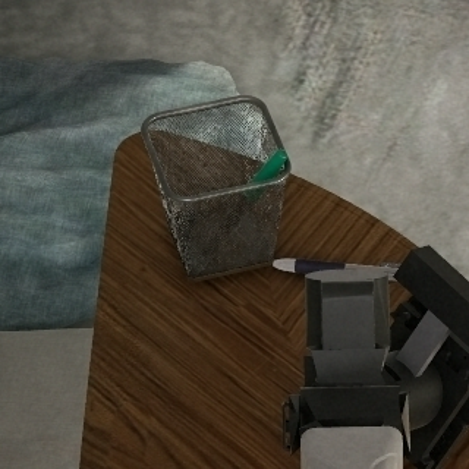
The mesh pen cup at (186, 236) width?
The width across the mesh pen cup at (186, 236) works out to 0.11 metres.
